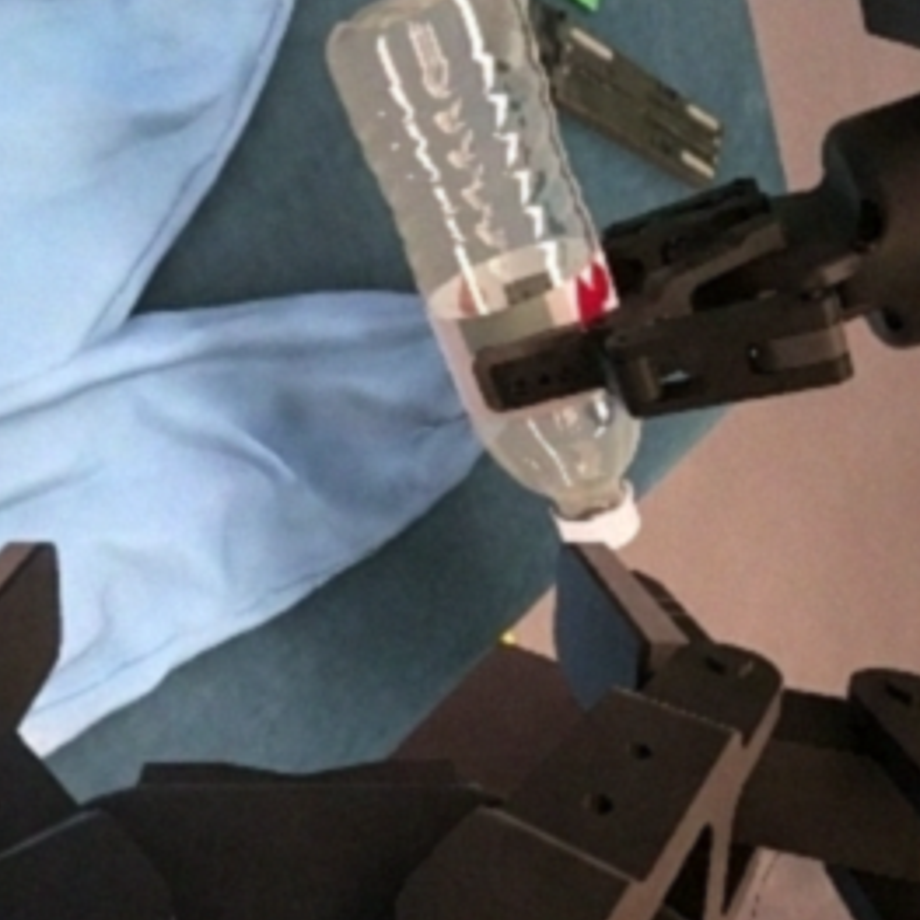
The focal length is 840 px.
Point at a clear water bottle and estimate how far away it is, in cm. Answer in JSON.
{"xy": [463, 50], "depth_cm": 24.4}
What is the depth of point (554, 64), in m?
0.56
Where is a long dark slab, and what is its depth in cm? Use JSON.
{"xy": [683, 138], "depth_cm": 65.8}
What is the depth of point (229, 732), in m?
0.45
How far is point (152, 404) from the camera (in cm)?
39.7
